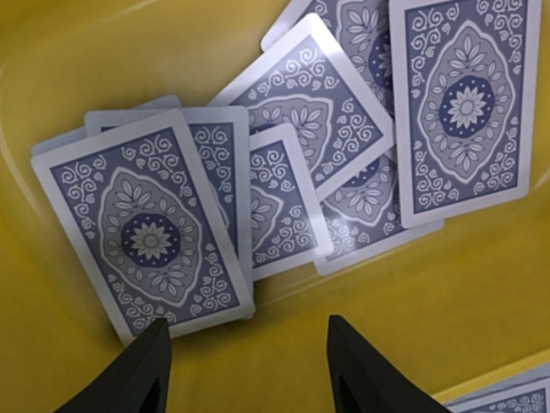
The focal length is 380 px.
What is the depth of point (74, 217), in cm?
14.1
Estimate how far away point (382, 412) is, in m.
0.066
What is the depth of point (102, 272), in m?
0.148
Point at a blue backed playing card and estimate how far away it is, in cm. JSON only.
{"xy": [283, 79], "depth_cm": 13.7}
